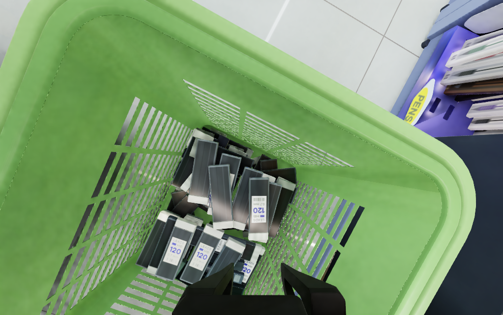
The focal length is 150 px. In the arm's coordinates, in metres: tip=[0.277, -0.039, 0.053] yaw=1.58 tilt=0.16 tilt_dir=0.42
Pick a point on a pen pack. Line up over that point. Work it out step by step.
Pen pack: at (498, 123)
Spot straight below the gripper: (252, 228)
Offset right in the picture ≈ 0.380 m
Offset up in the picture ≈ 0.166 m
Picture right, in the arm's axes = (cos(yaw), sin(yaw)) = (cos(1.58), sin(1.58)) = (-0.009, 1.000)
Picture up, in the arm's axes = (-sin(yaw), cos(yaw)) = (-1.000, -0.009)
Move = offset right * picture right + offset up * picture up = 0.380 * (-0.009, 1.000) + 0.166 * (-1.000, -0.009) = (-0.169, 0.379) m
Target = tip + move = (0.277, -0.039) + (-0.169, 0.379) = (0.108, 0.340) m
Length of the move = sqrt((-0.169)^2 + 0.379^2) = 0.415 m
Lined up before the move (within 0.02 m)? 0.415 >= 0.02, so no
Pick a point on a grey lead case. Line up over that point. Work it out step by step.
Grey lead case: at (198, 184)
Spot straight below the gripper: (252, 228)
Offset right in the picture ≈ -0.083 m
Offset up in the picture ≈ 0.070 m
Picture right, in the arm's axes = (cos(yaw), sin(yaw)) = (cos(1.58), sin(1.58)) = (-0.009, 1.000)
Picture up, in the arm's axes = (-sin(yaw), cos(yaw)) = (-1.000, -0.009)
Move = offset right * picture right + offset up * picture up = -0.083 * (-0.009, 1.000) + 0.070 * (-1.000, -0.009) = (-0.069, -0.084) m
Target = tip + move = (0.277, -0.039) + (-0.069, -0.084) = (0.208, -0.123) m
Length of the move = sqrt((-0.069)^2 + (-0.084)^2) = 0.109 m
Lined up before the move (within 0.02 m)? 0.109 >= 0.02, so no
